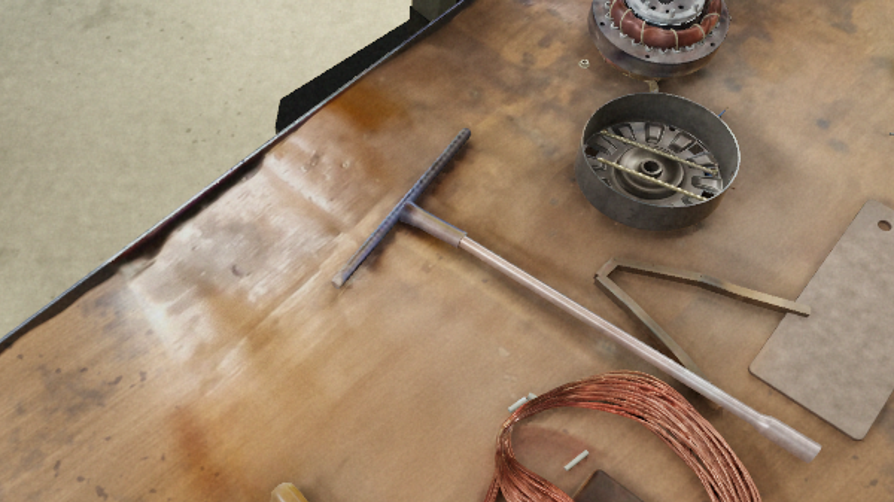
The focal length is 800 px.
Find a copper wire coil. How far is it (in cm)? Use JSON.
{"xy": [687, 429], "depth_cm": 63.3}
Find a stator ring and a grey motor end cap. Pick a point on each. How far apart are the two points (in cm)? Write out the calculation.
Stator ring: pixel (659, 60), depth ≈ 78.9 cm
Grey motor end cap: pixel (653, 125), depth ≈ 79.6 cm
Difference across the image ≈ 6.3 cm
Depth difference = 79.6 − 78.9 = 0.7 cm
Distance = √(difference across the image² + depth difference²) = √(6.3² + 0.7²) = 6.3 cm
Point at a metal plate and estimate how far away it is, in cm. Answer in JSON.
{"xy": [866, 292], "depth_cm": 70.8}
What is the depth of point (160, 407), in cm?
68.8
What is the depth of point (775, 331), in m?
0.693
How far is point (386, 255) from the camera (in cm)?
75.0
